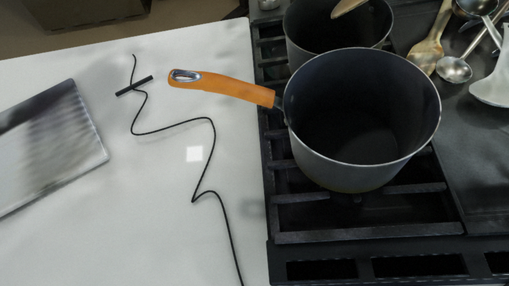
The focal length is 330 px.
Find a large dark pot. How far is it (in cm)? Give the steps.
Position in the image: (378, 98)
Edge pixels: (301, 66), (315, 183)
Size in pixels = sqrt((315 - 301)^2 + (183 - 66)^2) = 118 px
Physical size ≈ 17.5 cm
Depth = focal length * physical size / size in pixels = 330 * 17.5 / 118 = 48.9 cm
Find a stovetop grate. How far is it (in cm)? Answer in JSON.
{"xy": [315, 234], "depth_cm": 48.6}
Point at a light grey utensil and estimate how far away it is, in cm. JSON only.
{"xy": [505, 95], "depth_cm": 53.4}
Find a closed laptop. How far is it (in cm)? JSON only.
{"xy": [38, 131], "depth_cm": 72.2}
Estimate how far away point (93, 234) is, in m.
0.593
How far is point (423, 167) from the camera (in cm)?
57.4
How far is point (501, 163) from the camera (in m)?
0.488
